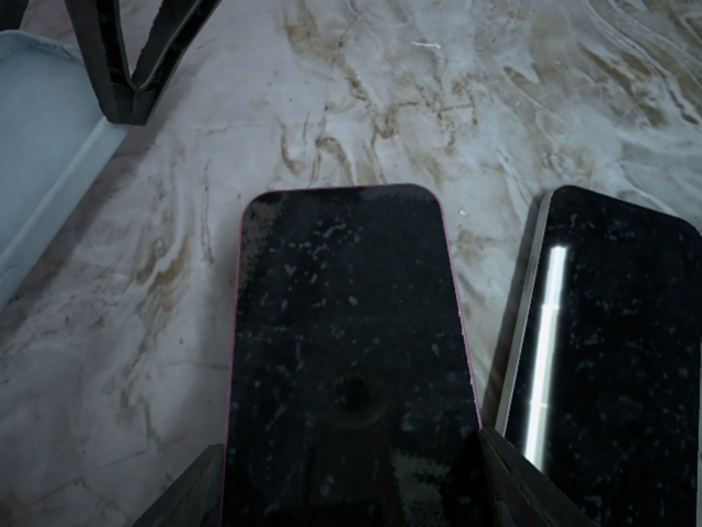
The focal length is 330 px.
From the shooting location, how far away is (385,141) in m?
0.177

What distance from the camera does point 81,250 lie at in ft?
0.523

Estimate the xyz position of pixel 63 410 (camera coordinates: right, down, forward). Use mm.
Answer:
(-120, 61, 138)

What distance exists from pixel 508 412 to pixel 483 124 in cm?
14.3

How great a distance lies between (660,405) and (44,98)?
0.884 ft

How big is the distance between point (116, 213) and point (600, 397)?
23.0 cm

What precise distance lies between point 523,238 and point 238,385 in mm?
140

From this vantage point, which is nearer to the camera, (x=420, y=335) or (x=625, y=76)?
(x=420, y=335)

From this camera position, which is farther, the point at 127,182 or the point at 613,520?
the point at 127,182

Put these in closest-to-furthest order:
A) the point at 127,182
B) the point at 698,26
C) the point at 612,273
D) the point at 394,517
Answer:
the point at 394,517 → the point at 612,273 → the point at 127,182 → the point at 698,26

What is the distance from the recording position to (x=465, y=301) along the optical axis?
0.151 metres

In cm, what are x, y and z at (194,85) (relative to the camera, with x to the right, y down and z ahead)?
(-8.9, -10.2, 19.0)

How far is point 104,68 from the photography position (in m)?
0.102

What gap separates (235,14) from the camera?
0.676 ft

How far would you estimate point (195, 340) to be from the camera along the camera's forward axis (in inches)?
5.76

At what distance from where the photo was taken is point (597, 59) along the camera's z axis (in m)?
0.193

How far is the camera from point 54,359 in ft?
0.473

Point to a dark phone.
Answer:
(338, 333)
